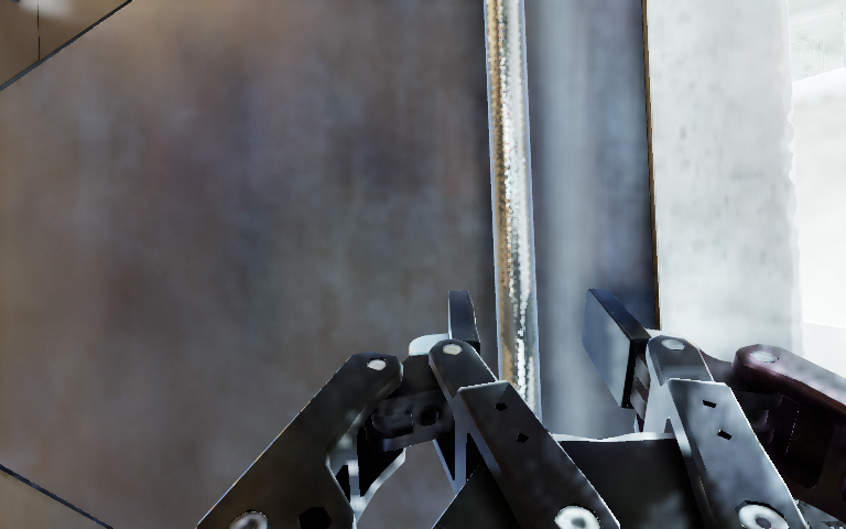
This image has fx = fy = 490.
Do you know how far the fingertips are from the point at 650,7?
Answer:
I'd put it at 4.2 inches.
Camera-to-point at 506,36 range?
Answer:
Depth: 6.5 inches.
With respect to the gripper, is the point at 743,45 located on the left or on the right?
Answer:
For the point at 743,45, it's right.
